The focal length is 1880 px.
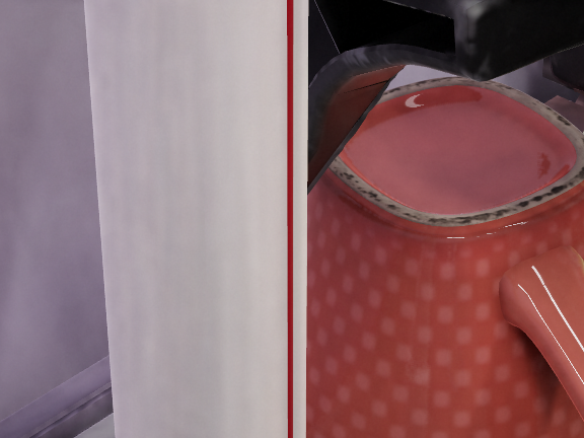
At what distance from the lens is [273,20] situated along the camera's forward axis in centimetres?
20.2

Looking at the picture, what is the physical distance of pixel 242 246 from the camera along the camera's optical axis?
0.216 m

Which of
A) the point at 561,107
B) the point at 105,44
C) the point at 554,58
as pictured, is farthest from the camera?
the point at 561,107

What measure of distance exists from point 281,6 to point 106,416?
30.3 centimetres

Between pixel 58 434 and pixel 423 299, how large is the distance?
16.9 cm

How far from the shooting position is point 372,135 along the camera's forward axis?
36.7cm

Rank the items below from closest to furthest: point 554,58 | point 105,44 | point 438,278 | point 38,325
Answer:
point 105,44 → point 438,278 → point 554,58 → point 38,325

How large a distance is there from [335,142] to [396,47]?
63mm

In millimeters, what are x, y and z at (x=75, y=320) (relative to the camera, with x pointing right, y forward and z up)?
(-60, 521, -28)

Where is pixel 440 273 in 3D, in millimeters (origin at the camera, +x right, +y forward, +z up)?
(27, 340, -10)

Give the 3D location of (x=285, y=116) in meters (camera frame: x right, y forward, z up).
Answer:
(-0.001, 0.210, 0.012)

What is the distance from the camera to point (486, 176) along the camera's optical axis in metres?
0.355

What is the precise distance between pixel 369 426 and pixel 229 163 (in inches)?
6.15

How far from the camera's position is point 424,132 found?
0.369m

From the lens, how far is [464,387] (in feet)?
1.144

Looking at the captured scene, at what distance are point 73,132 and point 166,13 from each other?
0.294 m

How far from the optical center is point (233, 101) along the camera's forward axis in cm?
20.5

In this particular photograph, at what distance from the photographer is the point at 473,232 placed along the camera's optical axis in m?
0.338

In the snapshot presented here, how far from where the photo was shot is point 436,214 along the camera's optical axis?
0.340m

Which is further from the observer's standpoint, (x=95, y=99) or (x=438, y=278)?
(x=438, y=278)

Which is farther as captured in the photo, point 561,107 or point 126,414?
point 561,107

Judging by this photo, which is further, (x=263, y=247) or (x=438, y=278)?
(x=438, y=278)

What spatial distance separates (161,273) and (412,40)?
0.053 meters
